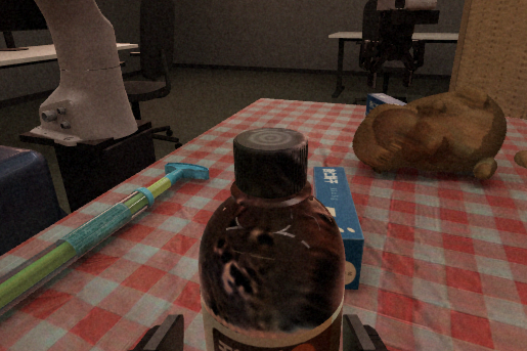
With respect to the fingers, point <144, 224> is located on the left.
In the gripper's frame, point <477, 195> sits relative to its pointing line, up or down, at 0.042 m up.
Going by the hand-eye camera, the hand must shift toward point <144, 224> up.
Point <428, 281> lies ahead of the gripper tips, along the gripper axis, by 0.170 m.
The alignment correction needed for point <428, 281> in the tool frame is 0.158 m right and 0.030 m down.
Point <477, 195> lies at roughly 0.513 m from the camera.
